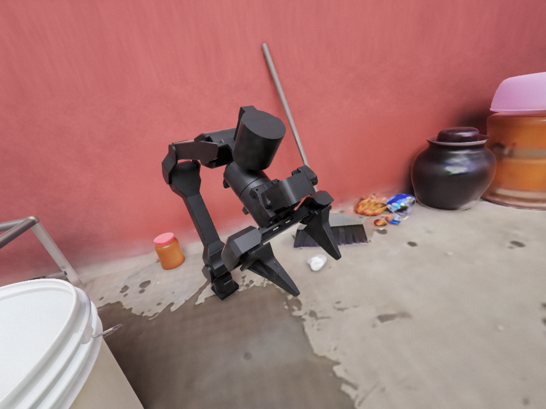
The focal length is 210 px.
Q: How far into the scene is the dark jar near (x=449, y=155), counting from the camera?
1. 317.1 cm
2. 127.7 cm
3. 81.0 cm
4. 201.2 cm
A: 3
Q: Depth to the white crumpled tissue near (x=316, y=263), please.
1. 68.5 cm
2. 128.0 cm
A: 1
Q: Checking: how far is the spot at pixel (x=383, y=358) from my camera right now?
1. 71.2 cm
2. 43.0 cm
A: 2
Q: How far into the scene is the blue packet near (x=401, y=205), counting from the camera?
1. 25.0 cm
2. 13.3 cm
3. 89.0 cm
4. 47.2 cm
A: 3
Q: What is the direct line distance between the spot at pixel (x=256, y=231) and the blue packet near (x=401, y=205)?
1. 184.3 cm
2. 84.3 cm
A: 2
Q: camera to the spot at pixel (x=374, y=252) distance pls
1. 72.2 cm
2. 45.6 cm
A: 1
